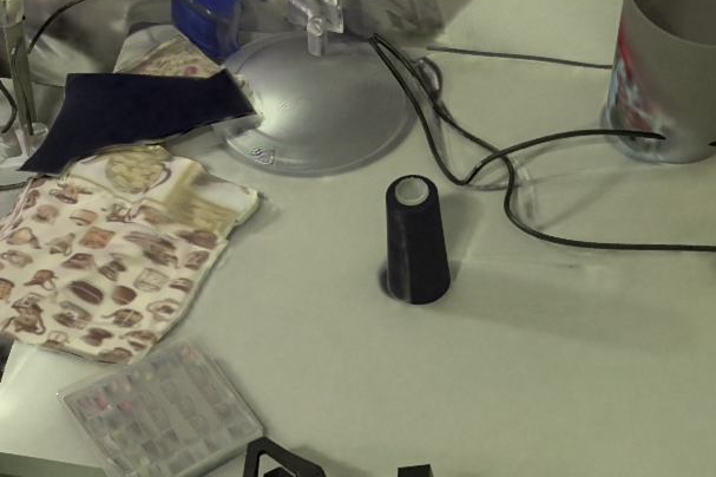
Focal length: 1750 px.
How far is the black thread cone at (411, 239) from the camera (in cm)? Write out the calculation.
Actual span ≈ 4.9 cm
Endpoints: (387, 240), (444, 239)
Span in pixels = sqrt((444 - 387)^2 + (240 - 239)^2) = 57 px
Distance from the camera = focal length * actual span / span in pixels = 1750 * 4.9 / 57 = 150.4 cm
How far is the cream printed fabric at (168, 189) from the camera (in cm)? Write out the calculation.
Actual span ≈ 16.0 cm
Endpoints: (86, 154), (243, 221)
Span in pixels = sqrt((243 - 86)^2 + (221 - 154)^2) = 171 px
Distance from the camera = focal length * actual span / span in pixels = 1750 * 16.0 / 171 = 163.7 cm
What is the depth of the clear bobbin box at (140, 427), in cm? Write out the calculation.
Actual span ≈ 12.1 cm
Endpoints: (93, 454), (227, 379)
Span in pixels = sqrt((227 - 93)^2 + (454 - 379)^2) = 154 px
Distance from the camera = focal length * actual span / span in pixels = 1750 * 12.1 / 154 = 137.5 cm
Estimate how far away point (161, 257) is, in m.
1.535
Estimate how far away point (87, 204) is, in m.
1.551
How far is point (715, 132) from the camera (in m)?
1.667
